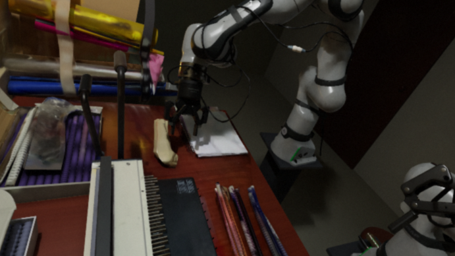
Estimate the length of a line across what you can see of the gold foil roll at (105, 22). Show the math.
Physical span ~ 10.3 cm
Edge pixels: (101, 38), (108, 13)
Span in the image = sqrt((108 - 101)**2 + (38 - 13)**2) = 26 px
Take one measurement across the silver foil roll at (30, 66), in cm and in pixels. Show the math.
Physical span ~ 8.0 cm
Edge pixels: (30, 77), (32, 54)
Span in the image = sqrt((32 - 30)**2 + (77 - 54)**2) = 23 px
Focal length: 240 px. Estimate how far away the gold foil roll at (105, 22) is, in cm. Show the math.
Depth = focal length * physical span / span in the image = 240 * 10.3 / 26 = 95.1 cm
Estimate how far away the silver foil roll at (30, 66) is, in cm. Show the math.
Depth = focal length * physical span / span in the image = 240 * 8.0 / 23 = 83.5 cm
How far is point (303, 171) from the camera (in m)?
2.21
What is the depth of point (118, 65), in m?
0.49
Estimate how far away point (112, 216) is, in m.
0.45
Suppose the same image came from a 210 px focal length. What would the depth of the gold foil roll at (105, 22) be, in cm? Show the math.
Depth = focal length * physical span / span in the image = 210 * 10.3 / 26 = 83.2 cm
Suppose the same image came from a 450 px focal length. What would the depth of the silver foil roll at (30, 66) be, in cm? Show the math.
Depth = focal length * physical span / span in the image = 450 * 8.0 / 23 = 156.5 cm
